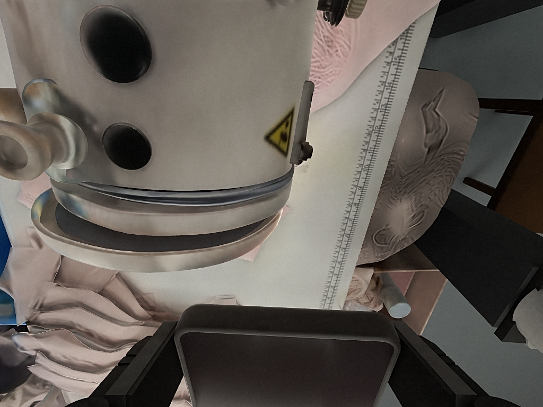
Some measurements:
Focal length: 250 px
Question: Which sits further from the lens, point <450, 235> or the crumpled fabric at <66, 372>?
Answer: point <450, 235>

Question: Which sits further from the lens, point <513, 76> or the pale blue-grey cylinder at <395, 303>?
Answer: point <513, 76>

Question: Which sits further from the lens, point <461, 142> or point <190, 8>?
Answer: point <461, 142>

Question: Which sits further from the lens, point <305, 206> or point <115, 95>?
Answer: point <305, 206>

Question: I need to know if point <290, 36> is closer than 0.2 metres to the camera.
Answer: yes

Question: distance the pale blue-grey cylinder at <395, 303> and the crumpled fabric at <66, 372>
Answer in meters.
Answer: 0.738 metres

